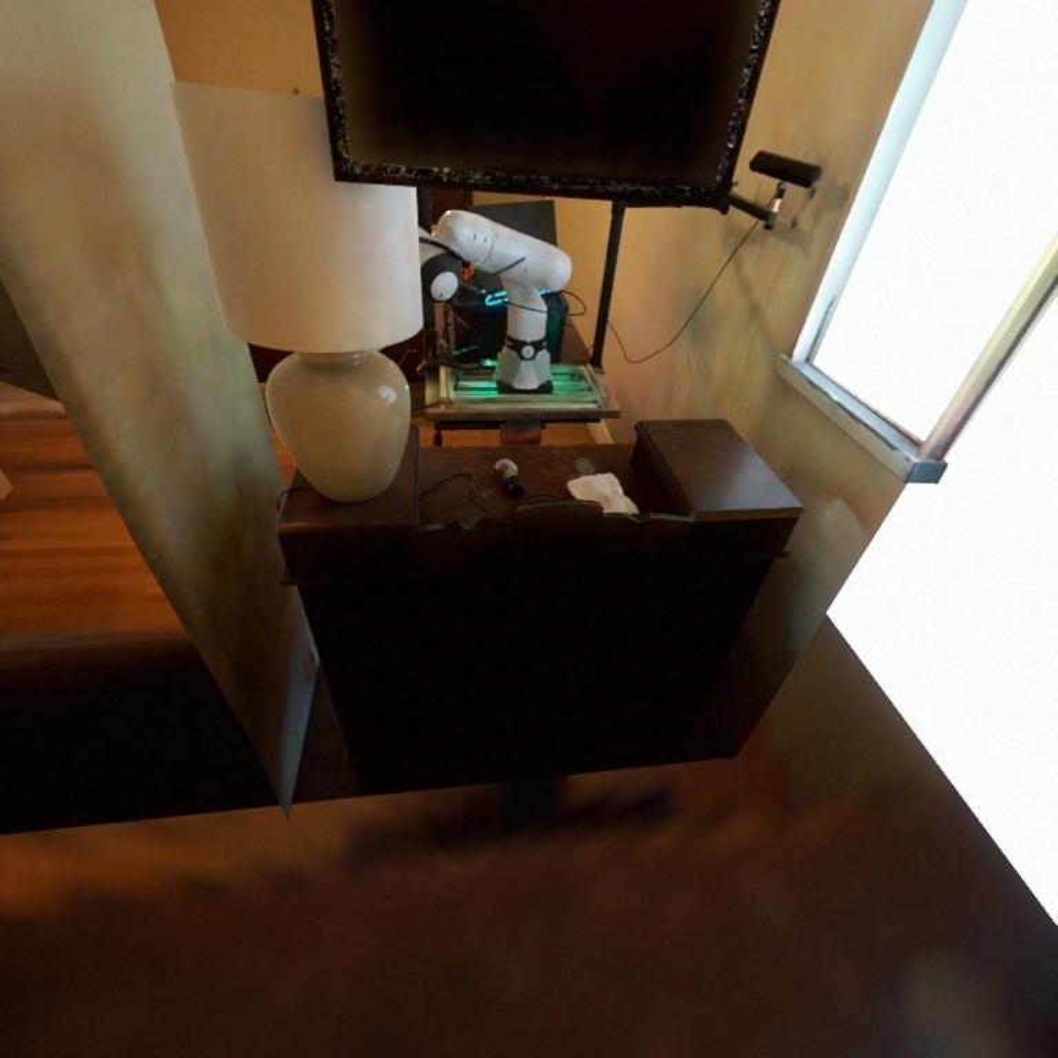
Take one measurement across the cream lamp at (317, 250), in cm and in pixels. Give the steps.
True span ≈ 55.6 cm
Edges: (281, 93), (374, 497)
Span in pixels = sqrt((374 - 281)^2 + (497 - 93)^2) = 415 px
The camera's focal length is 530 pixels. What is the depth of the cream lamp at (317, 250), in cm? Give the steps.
Distance = focal length * true span / span in pixels = 530 * 55.6 / 415 = 71.0 cm
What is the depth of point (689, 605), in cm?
121.7
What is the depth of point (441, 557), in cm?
99.4
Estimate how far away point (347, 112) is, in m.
0.55
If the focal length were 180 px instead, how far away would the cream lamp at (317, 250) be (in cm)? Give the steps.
Distance = focal length * true span / span in pixels = 180 * 55.6 / 415 = 24.1 cm
